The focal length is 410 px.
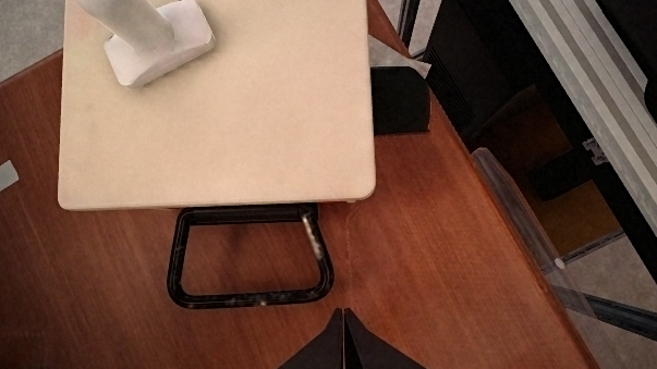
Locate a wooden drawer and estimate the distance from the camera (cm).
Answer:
[297, 211], 23.2 cm

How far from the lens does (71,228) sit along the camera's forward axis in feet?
0.96

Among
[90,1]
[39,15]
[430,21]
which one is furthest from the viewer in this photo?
[39,15]

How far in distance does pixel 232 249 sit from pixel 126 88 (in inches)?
5.13

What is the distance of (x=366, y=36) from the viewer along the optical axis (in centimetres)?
18.5

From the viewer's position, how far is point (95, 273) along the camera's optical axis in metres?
0.29

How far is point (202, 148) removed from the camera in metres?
0.18

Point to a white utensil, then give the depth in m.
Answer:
(183, 29), 0.182 m

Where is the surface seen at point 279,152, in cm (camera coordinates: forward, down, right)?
(18.2, -1.4, -2.2)

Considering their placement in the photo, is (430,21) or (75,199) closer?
(75,199)

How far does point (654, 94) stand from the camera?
0.858ft

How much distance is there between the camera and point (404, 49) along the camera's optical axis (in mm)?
289

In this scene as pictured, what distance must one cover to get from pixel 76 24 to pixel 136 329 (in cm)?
19.7

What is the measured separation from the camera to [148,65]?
0.594 feet

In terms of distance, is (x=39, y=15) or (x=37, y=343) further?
(x=39, y=15)

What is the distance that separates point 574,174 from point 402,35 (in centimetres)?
38.2

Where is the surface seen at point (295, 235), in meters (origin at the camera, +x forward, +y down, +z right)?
(0.278, 0.035, -0.022)

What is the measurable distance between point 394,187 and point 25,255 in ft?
0.89

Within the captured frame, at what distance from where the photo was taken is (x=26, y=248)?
0.29 meters
